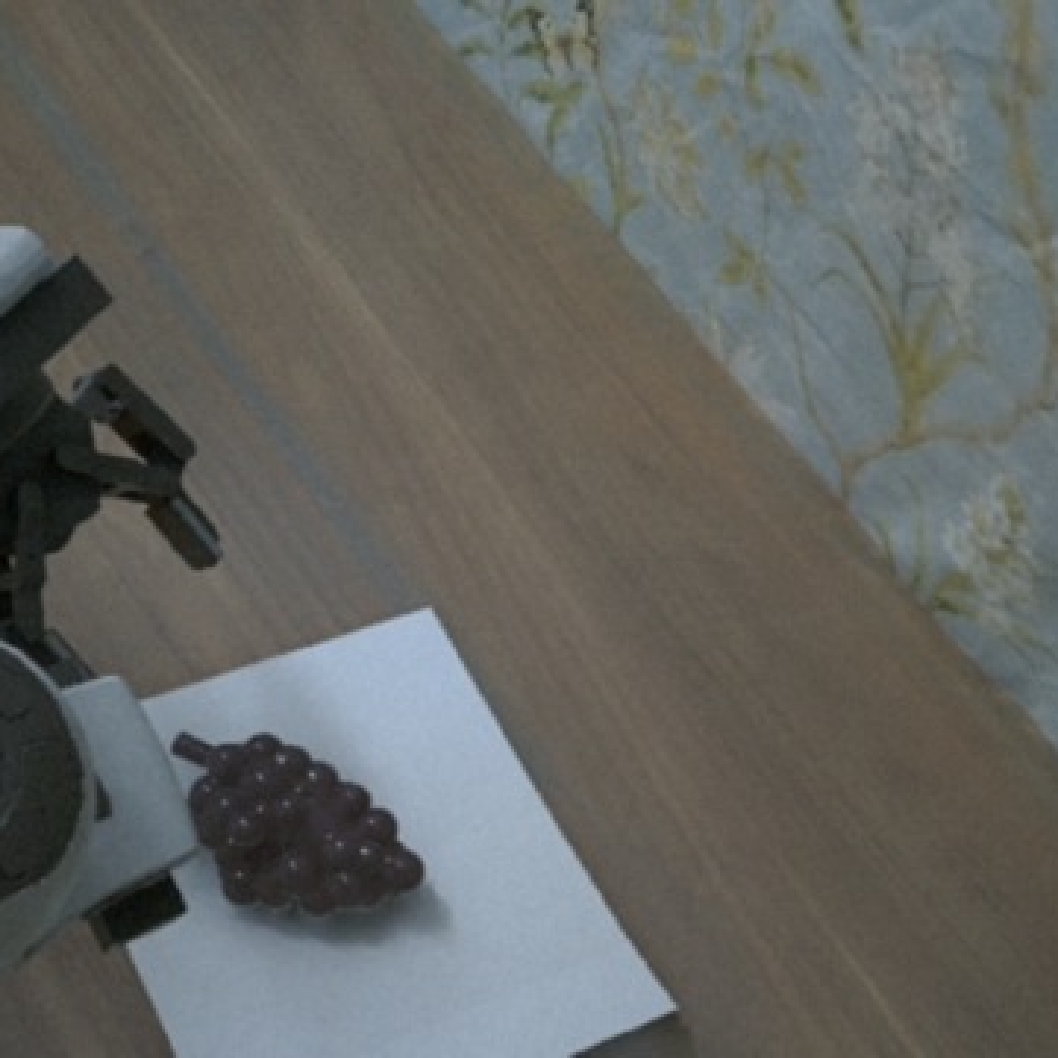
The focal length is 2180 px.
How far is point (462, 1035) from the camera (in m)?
1.021
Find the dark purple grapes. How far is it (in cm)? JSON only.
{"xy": [263, 850], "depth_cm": 104.5}
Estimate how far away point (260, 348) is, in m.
1.305
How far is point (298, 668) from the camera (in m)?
1.154
